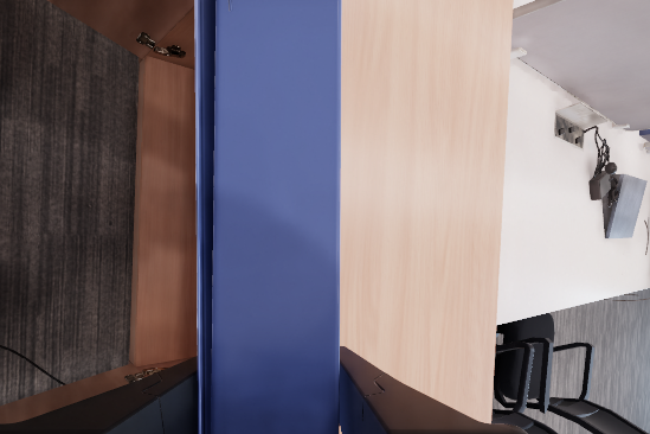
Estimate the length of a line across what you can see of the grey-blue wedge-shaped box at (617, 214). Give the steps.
Actual size: about 25.0 cm
Endpoints: (611, 238), (628, 175)
Size in pixels = sqrt((628 - 611)^2 + (238 - 175)^2) = 65 px
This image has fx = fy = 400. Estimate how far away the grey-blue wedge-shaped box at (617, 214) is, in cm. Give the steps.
Depth = focal length * actual size / size in pixels = 400 * 25.0 / 65 = 153.8 cm
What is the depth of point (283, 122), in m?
0.109
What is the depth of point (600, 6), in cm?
76.7
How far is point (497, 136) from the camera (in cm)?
69.9
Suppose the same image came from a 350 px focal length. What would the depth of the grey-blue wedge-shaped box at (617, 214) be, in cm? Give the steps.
Depth = focal length * actual size / size in pixels = 350 * 25.0 / 65 = 134.6 cm
